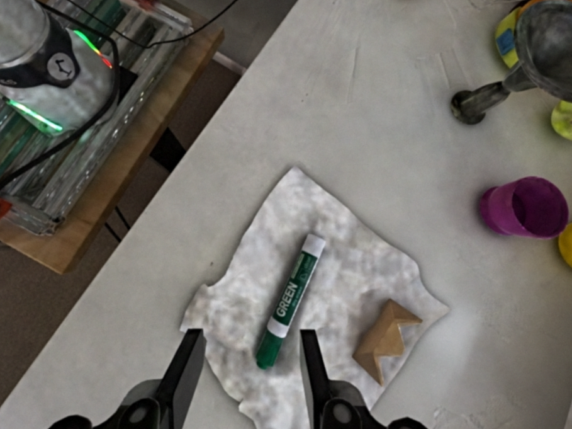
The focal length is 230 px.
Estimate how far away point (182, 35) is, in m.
0.482
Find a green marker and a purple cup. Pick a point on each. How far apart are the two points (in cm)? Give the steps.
Green marker: pixel (280, 312), depth ≈ 19.7 cm
Purple cup: pixel (507, 208), depth ≈ 21.2 cm
Difference across the image ≈ 23.0 cm
Depth difference = 21.2 - 19.7 = 1.5 cm
Straight-line distance = √(difference across the image² + depth difference²) = √(23.0² + 1.5²) = 23.0 cm
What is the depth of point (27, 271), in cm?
117.3
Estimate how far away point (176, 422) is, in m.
0.084
